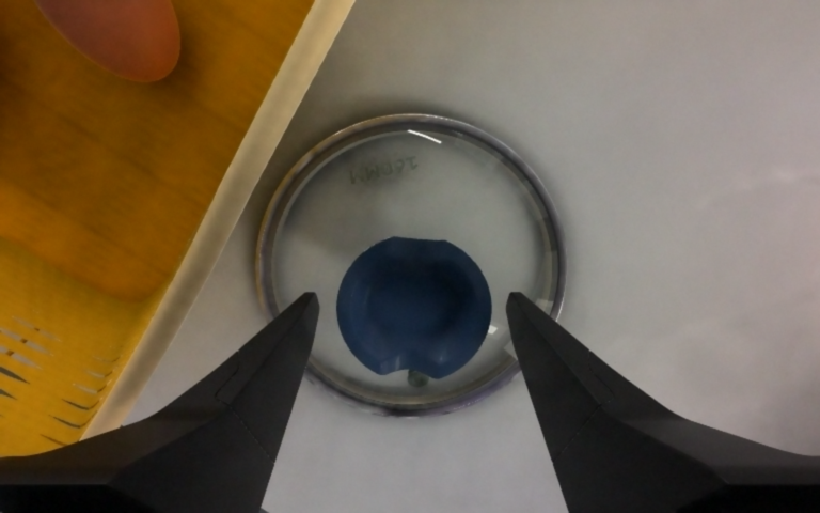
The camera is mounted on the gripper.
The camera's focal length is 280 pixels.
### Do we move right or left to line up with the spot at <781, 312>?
right

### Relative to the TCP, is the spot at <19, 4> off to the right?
No.

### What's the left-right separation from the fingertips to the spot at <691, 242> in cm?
right: 16

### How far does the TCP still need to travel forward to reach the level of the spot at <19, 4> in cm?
9

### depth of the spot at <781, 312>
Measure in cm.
17

